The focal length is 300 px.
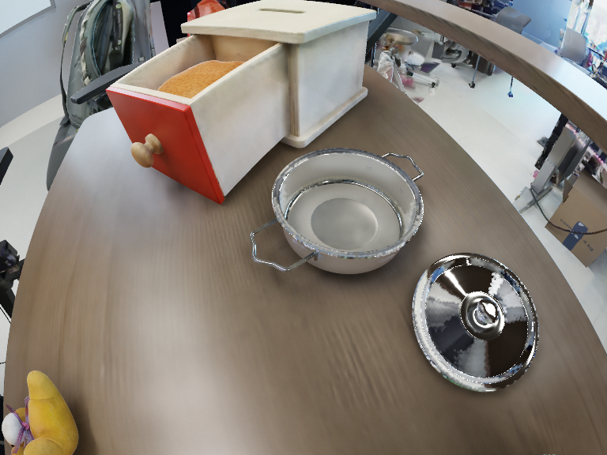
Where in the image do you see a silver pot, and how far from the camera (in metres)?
[321,196], 0.228 metres

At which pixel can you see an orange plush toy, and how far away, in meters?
(41, 415), 0.091 meters

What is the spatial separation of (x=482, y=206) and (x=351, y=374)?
0.587 ft

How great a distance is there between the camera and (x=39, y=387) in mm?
99

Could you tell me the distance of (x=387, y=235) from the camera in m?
0.204

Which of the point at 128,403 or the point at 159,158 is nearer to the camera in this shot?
the point at 128,403

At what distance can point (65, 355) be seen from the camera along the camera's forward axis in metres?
0.141

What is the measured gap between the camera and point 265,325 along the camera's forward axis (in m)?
0.165

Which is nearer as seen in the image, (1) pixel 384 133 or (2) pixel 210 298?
(2) pixel 210 298

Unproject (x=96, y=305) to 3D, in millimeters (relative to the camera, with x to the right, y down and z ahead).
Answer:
(-143, 54, 167)

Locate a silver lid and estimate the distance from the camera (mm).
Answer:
[488,311], 151 mm

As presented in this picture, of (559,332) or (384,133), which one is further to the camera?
(384,133)

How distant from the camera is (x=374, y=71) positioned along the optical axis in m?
0.399

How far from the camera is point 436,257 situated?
7.59 inches

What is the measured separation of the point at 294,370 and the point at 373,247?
0.096 metres

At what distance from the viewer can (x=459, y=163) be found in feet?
0.854

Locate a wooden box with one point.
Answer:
[322, 63]

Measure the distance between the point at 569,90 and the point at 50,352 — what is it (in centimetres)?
36.5

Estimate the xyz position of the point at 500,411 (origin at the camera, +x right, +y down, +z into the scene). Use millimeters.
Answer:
(115, 107, 124)

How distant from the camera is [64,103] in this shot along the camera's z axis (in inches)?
32.94

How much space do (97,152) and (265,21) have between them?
234 millimetres
